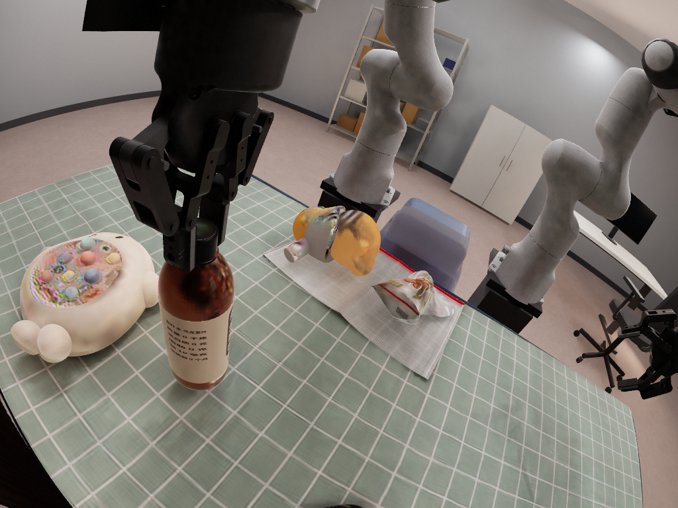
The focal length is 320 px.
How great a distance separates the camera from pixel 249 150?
0.725 feet

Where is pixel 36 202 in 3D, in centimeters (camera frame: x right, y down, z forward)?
(-59.8, -10.3, 43.3)

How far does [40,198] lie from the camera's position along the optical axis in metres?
0.45

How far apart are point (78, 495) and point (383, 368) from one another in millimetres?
416

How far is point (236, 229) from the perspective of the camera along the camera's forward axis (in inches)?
23.14

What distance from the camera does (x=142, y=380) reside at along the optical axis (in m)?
0.31

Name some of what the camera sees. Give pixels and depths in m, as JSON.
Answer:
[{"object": "white toy", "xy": [80, 309], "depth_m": 0.280}, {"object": "white snack bag", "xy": [402, 303], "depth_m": 0.476}, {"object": "orange toy", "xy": [334, 235], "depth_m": 0.518}, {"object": "brown tea bottle", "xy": [204, 288], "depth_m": 0.218}]

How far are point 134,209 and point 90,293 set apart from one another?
0.25m

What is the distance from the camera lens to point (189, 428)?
28.7 centimetres

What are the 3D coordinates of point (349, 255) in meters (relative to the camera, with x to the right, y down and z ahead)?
(0.018, 0.003, 0.532)

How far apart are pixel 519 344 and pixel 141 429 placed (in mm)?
676

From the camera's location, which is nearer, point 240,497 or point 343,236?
point 240,497

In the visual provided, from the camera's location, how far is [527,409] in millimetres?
453

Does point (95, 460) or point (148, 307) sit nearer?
point (95, 460)

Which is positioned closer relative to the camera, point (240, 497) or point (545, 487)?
point (240, 497)

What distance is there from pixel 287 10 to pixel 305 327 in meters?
0.41

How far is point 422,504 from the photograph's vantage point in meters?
0.29

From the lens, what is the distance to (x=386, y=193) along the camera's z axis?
2.989 feet
